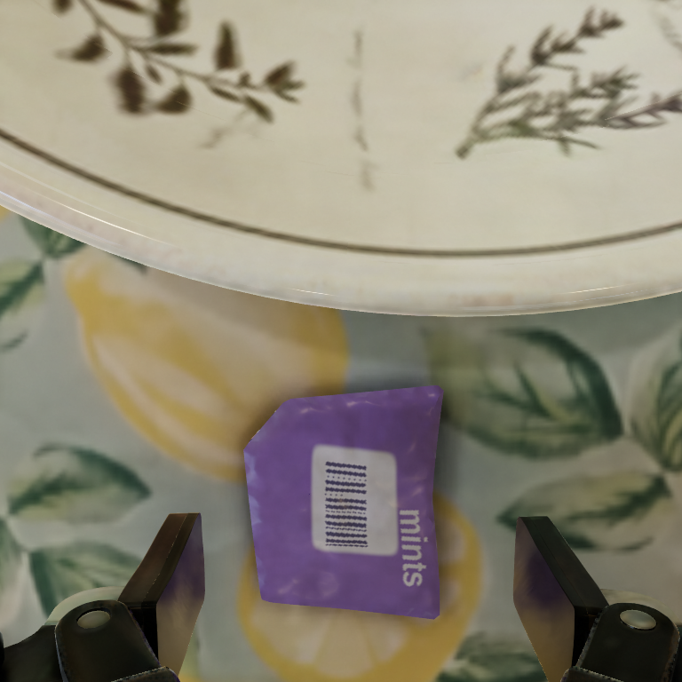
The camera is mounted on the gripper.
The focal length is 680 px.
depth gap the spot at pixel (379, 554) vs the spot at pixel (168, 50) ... 5 cm
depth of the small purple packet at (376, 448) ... 18 cm
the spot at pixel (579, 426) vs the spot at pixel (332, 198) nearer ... The spot at pixel (332, 198)
